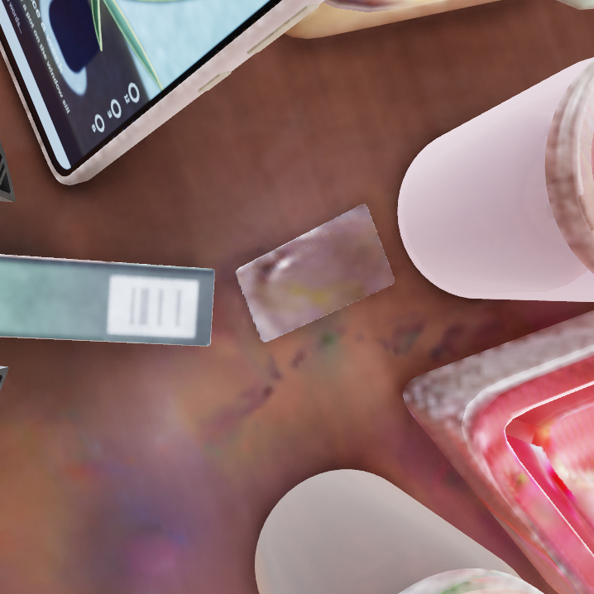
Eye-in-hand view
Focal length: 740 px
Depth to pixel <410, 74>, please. Depth: 27.9 cm.
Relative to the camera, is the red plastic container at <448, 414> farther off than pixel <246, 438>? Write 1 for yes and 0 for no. 0
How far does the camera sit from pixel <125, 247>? I'd say 25.5 cm.
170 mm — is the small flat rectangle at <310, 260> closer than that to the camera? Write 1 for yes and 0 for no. 0
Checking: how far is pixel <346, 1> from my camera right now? I'd estimate 15.9 cm.
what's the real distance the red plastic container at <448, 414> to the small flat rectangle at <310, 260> That's roughly 8.7 cm.
